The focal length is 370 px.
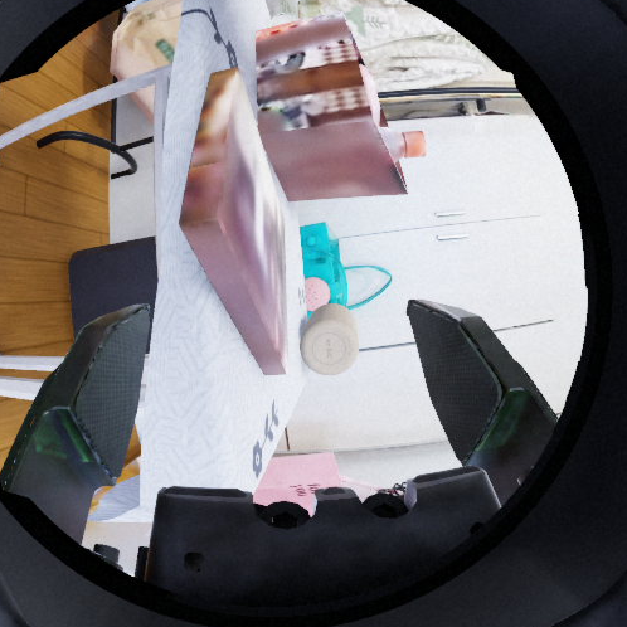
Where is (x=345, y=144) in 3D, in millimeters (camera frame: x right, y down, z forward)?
(33, -161, 326)

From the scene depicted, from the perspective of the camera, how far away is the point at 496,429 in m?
0.073

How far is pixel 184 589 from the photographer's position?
0.90 inches

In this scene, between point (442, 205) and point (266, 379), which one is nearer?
point (266, 379)

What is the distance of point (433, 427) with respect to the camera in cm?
116.2

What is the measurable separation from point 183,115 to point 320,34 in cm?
25.6

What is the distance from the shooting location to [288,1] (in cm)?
105.3

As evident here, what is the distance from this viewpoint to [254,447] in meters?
0.218

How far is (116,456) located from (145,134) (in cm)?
139.0

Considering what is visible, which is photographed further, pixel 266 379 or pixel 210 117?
pixel 266 379

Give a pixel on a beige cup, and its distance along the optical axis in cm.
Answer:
[325, 345], 44.6 cm

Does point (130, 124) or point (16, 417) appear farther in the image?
point (130, 124)

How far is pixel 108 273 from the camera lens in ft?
2.960

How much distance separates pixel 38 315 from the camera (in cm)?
80.7

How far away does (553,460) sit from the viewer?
0.013m

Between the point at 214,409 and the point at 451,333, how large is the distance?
12.7 cm

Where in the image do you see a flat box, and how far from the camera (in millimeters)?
(233,254), 149 millimeters

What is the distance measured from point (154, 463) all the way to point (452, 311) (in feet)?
0.558

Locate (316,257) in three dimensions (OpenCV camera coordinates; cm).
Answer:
(0.8, -13.7, 89.6)
